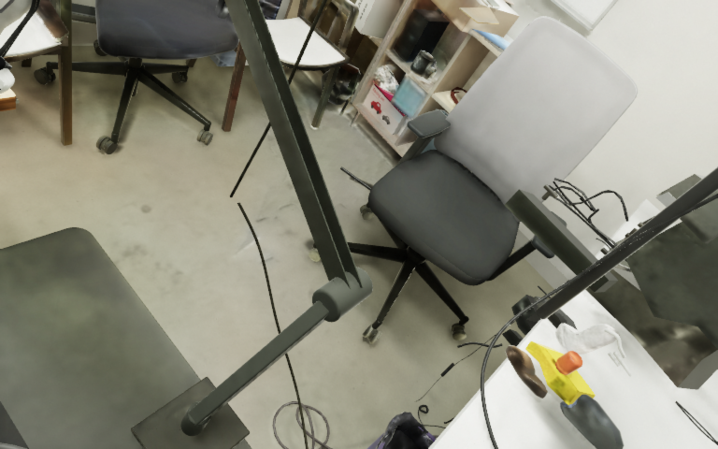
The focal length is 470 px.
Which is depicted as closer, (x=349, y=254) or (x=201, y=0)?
(x=349, y=254)

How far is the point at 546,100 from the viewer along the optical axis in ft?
5.387

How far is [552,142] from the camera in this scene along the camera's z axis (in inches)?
64.46

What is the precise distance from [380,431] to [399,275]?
0.593 meters

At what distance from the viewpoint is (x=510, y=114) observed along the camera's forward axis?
5.554 ft

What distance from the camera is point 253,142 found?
7.278 ft

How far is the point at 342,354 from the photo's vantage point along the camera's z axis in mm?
1693

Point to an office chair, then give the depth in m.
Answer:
(192, 21), 1.785 m

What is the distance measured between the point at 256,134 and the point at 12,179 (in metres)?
1.007

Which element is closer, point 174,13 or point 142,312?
point 142,312

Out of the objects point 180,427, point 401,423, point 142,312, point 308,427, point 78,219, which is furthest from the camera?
point 78,219

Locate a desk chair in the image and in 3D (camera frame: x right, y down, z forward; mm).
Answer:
(461,214), at (373, -36, 1717)

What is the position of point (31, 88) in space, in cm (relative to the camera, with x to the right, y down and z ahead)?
(-126.9, -52.7, 182.7)

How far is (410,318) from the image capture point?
1.953 meters

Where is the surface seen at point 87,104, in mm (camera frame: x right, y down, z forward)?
(-1096, -485, 1905)

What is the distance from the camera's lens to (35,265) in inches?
20.67

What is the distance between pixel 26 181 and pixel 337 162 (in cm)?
132.3

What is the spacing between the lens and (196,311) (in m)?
1.545

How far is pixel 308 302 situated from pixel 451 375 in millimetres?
632
